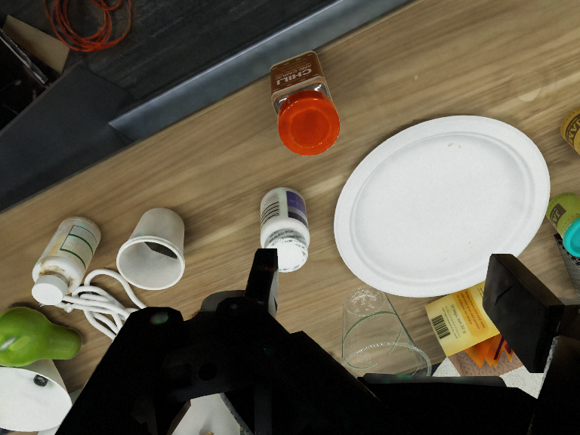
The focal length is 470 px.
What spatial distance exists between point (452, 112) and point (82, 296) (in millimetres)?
433

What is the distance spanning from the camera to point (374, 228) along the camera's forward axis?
0.511 m

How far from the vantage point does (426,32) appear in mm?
402

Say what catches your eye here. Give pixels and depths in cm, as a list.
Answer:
- white coiled cord [109, 306]: 52.3 cm
- white plate [405, 234]: 51.7 cm
- white bottle [78, 232]: 46.6 cm
- green pear [40, 337]: 52.9 cm
- white cup [142, 269]: 47.2 cm

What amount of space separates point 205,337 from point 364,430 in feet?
0.167

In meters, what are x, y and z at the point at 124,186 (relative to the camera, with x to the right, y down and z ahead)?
(-0.163, -0.031, 0.470)

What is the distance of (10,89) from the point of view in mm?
1470

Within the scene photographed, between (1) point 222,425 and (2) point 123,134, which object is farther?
(2) point 123,134

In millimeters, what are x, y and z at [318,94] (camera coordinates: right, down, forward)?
(19, -84, 326)

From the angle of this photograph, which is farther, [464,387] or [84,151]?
[84,151]

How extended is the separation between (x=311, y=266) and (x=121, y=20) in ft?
3.816

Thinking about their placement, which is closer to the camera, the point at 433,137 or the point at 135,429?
the point at 135,429

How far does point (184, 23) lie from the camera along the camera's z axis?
138.7 centimetres

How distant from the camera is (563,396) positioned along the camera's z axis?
3.31 inches

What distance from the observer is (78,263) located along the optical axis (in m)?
0.440

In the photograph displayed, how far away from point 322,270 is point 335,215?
9.3 cm

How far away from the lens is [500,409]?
0.299 ft

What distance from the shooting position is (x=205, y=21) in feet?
4.552
